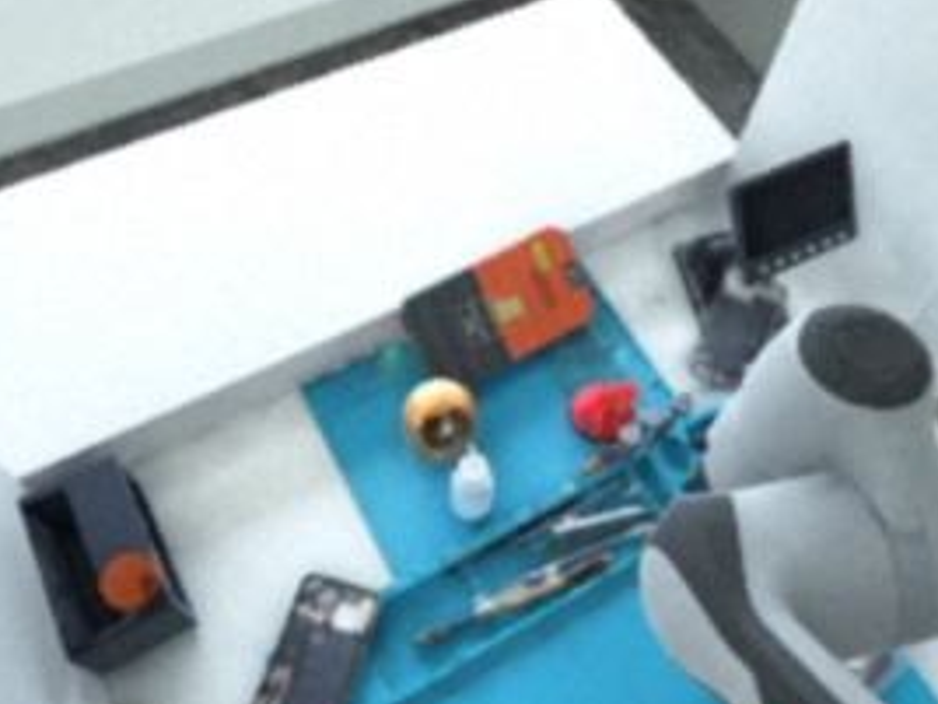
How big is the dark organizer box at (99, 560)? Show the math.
Physical span ≈ 15.9 cm
Edge pixels: (64, 476), (139, 656)
Apparent span = √((139 − 64)² + (656 − 476)²) = 195 px
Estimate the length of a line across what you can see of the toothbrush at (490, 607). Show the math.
Physical span ≈ 19.1 cm
Edge pixels: (409, 641), (613, 557)
Apparent span = √((613 − 409)² + (641 − 557)²) = 221 px
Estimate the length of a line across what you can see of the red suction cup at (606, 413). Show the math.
Physical span ≈ 6.3 cm
Edge pixels: (570, 418), (636, 410)
Apparent span = √((636 − 570)² + (418 − 410)²) = 66 px
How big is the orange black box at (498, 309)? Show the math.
Physical span ≈ 19.1 cm
Edge pixels: (416, 353), (580, 267)
Apparent span = √((580 − 416)² + (353 − 267)²) = 185 px
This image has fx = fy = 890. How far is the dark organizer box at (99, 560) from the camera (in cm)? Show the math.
Depth = focal length × physical span ÷ apparent span = 890 × 15.9 ÷ 195 = 72.6 cm
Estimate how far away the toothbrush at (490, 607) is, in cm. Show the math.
Depth = focal length × physical span ÷ apparent span = 890 × 19.1 ÷ 221 = 76.9 cm
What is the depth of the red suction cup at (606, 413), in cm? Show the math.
Depth = focal length × physical span ÷ apparent span = 890 × 6.3 ÷ 66 = 85.0 cm
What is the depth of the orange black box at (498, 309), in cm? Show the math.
Depth = focal length × physical span ÷ apparent span = 890 × 19.1 ÷ 185 = 91.9 cm
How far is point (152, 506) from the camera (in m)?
0.804
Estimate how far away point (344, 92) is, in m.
0.988
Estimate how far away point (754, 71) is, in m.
2.261
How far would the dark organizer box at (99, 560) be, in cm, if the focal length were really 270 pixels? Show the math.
Depth = focal length × physical span ÷ apparent span = 270 × 15.9 ÷ 195 = 22.0 cm
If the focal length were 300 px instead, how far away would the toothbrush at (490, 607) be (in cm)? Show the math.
Depth = focal length × physical span ÷ apparent span = 300 × 19.1 ÷ 221 = 25.9 cm
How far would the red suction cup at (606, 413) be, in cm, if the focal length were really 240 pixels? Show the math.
Depth = focal length × physical span ÷ apparent span = 240 × 6.3 ÷ 66 = 22.9 cm
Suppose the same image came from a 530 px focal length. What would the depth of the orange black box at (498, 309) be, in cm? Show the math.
Depth = focal length × physical span ÷ apparent span = 530 × 19.1 ÷ 185 = 54.7 cm
